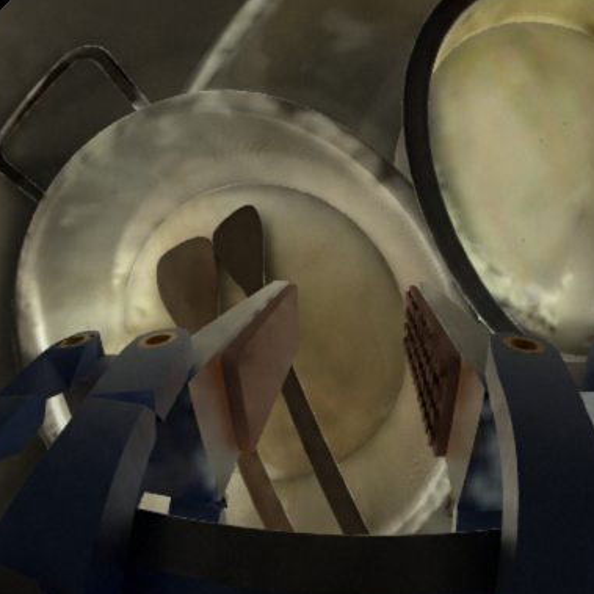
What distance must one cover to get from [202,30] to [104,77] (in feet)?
0.29

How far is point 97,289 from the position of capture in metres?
0.22

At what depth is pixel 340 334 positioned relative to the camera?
8.89 inches

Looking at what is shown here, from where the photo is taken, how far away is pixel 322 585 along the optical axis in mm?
16

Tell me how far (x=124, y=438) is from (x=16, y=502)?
0.01 m

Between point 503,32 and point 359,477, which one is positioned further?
point 359,477

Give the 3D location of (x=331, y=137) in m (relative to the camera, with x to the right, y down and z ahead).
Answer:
(0.010, -0.059, 0.118)

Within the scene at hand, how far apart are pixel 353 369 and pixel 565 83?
22.5 cm

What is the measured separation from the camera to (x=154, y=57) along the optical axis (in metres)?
0.18

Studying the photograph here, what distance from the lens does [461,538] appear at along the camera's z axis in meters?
0.02

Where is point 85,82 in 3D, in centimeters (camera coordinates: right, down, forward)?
(-12.4, -12.6, 15.0)

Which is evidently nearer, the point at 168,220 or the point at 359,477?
the point at 359,477

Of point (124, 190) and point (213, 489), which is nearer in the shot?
point (213, 489)

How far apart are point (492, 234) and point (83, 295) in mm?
248

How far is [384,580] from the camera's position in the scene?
1.5 centimetres

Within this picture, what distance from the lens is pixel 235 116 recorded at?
13.0 cm

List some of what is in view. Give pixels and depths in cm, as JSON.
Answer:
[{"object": "wooden spoon", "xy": [334, 496], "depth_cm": 15.5}]

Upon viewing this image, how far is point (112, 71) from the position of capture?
116mm
